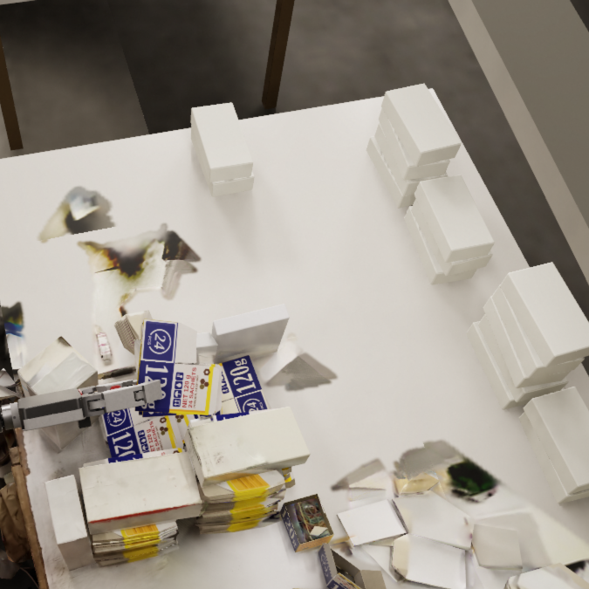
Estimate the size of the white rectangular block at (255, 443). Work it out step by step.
Physical span ≈ 23.8 cm
Endpoints: (190, 458), (301, 433)
Apparent span = √((301 - 190)² + (458 - 433)²) = 114 px
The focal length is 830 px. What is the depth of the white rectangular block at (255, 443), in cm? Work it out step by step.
Distance = focal length × physical span / apparent span = 830 × 23.8 / 114 = 173.3 cm
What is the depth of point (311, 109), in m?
2.506
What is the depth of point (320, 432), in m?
1.994
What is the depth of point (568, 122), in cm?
88.4
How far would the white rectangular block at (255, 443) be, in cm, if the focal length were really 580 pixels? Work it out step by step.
Distance = focal length × physical span / apparent span = 580 × 23.8 / 114 = 121.1 cm
